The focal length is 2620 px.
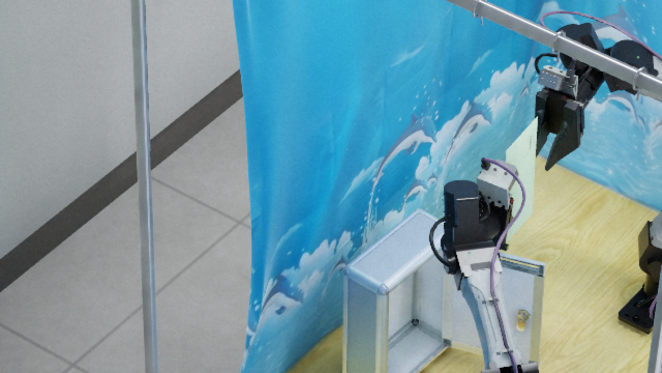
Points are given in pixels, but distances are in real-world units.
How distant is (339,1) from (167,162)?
6.937 ft

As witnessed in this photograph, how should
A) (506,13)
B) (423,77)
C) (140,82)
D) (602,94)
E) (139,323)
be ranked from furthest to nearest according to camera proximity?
(139,323)
(602,94)
(423,77)
(140,82)
(506,13)

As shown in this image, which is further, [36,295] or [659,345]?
[36,295]

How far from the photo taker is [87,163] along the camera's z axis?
6.059 meters

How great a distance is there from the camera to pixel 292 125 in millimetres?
4284

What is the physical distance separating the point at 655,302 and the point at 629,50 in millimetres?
514

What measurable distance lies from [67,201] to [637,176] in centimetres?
156.5

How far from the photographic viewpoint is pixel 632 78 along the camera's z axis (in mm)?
3469

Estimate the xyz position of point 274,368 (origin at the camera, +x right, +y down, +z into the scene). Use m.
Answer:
(-0.100, 0.323, 4.655)

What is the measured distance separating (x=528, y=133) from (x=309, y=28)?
44.5 cm

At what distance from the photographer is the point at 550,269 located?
4938mm

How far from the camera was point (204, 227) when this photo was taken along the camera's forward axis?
6.134 m

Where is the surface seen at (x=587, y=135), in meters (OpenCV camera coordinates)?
(0.497, -0.099, 5.081)

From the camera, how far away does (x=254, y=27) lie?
13.335 feet

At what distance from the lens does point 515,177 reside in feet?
13.958

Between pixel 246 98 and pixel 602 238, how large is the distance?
113.4 cm

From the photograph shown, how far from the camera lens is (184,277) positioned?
600.1cm

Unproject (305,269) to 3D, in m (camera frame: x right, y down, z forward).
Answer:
(-0.044, 0.144, 4.537)

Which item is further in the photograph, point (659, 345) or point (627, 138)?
point (627, 138)

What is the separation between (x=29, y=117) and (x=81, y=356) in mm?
540

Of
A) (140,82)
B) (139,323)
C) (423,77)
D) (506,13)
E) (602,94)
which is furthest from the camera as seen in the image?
(139,323)

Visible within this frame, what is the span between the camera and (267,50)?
161.86 inches
